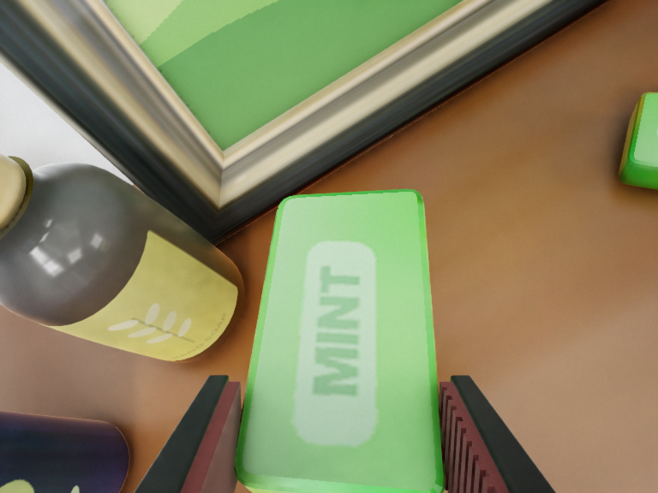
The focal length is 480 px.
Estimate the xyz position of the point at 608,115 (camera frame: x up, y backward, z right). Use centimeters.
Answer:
(7.8, -28.6, 16.7)

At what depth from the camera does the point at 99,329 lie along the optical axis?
8.58 inches

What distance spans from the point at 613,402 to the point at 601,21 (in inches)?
9.43

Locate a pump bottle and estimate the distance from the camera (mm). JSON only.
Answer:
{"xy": [102, 283], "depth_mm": 197}

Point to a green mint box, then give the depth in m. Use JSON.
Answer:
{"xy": [368, 371], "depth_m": 0.117}

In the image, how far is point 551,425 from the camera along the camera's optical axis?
233mm

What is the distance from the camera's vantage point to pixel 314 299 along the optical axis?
128mm

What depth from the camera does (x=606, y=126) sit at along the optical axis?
0.284 metres

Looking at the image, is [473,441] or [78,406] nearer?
[473,441]

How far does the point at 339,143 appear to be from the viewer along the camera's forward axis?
30.4 cm

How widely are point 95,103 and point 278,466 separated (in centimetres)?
19.5

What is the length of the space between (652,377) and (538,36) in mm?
213

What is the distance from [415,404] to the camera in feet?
0.370

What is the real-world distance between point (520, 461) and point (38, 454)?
0.757 ft

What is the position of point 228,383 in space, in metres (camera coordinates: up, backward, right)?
(-0.032, -0.113, -0.024)

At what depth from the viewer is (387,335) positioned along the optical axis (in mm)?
122

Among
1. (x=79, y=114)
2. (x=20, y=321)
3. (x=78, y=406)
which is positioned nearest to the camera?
(x=79, y=114)

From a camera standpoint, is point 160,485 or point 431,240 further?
point 431,240

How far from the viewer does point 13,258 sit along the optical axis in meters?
0.184
